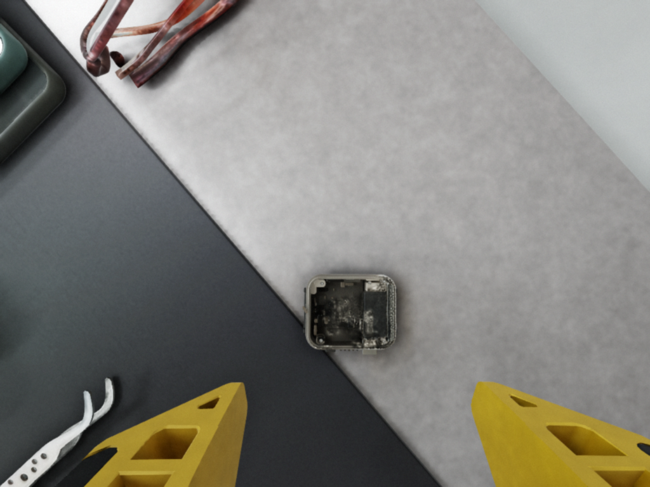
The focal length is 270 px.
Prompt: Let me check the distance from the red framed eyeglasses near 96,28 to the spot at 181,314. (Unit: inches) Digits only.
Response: 5.5

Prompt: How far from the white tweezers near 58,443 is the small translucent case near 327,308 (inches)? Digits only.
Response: 5.5

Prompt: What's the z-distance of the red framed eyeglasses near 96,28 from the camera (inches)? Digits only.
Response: 4.9

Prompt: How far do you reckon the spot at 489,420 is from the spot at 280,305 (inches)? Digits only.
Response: 3.7

